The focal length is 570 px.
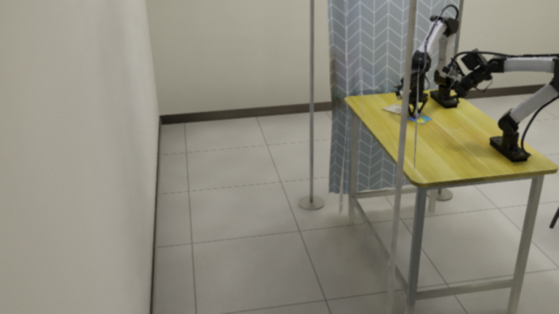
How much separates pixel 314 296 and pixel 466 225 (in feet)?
3.487

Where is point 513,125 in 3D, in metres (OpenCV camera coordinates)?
(0.930, -0.126, 2.248)

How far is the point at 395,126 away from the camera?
2604 millimetres

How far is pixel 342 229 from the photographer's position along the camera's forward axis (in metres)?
3.185

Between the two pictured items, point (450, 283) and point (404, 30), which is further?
point (404, 30)

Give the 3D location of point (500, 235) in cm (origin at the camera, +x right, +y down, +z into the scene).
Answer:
(121.0, 42.9, 309.8)

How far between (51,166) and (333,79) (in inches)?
85.40

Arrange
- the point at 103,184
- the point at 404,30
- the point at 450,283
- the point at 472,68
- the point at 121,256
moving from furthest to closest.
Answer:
the point at 404,30, the point at 450,283, the point at 472,68, the point at 121,256, the point at 103,184

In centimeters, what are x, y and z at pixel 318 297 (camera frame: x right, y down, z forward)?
(18.3, 66.3, 266.1)

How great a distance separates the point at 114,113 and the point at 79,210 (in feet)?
2.533

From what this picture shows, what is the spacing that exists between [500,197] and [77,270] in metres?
2.905

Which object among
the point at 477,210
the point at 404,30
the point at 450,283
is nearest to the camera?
the point at 450,283

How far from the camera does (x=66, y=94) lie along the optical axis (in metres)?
1.222

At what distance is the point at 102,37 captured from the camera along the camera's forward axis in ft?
6.067

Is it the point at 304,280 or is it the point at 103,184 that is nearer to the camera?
the point at 103,184

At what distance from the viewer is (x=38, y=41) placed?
1.027 m

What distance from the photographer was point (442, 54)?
2.734 metres

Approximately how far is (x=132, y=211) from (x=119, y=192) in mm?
325

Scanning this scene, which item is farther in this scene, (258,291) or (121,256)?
(258,291)

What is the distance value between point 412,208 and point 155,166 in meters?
1.633

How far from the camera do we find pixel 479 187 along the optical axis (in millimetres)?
3582

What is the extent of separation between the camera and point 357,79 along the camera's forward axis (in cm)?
301.2

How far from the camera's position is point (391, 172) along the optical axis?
3.308 metres
